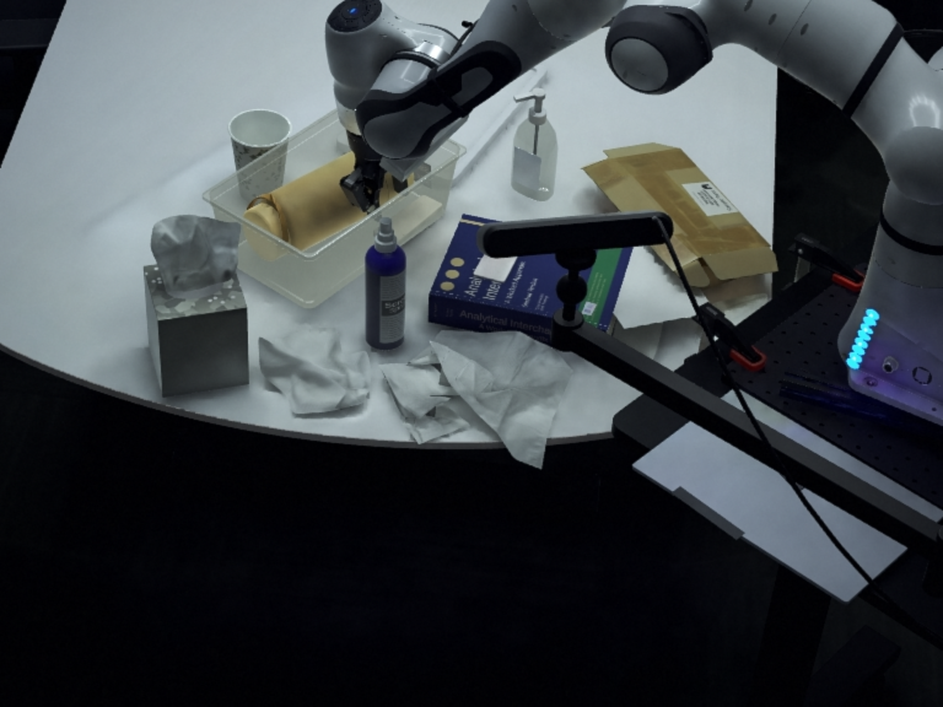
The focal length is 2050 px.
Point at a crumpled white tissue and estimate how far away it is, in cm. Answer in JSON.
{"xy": [511, 384], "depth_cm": 260.2}
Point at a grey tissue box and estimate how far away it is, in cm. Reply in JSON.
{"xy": [182, 352], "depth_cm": 251.8}
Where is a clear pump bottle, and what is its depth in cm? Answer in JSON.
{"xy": [532, 168], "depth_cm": 285.6}
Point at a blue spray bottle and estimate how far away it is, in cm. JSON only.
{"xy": [384, 306], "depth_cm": 259.4}
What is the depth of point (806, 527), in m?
2.234
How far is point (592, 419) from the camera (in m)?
2.574
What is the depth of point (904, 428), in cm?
235.5
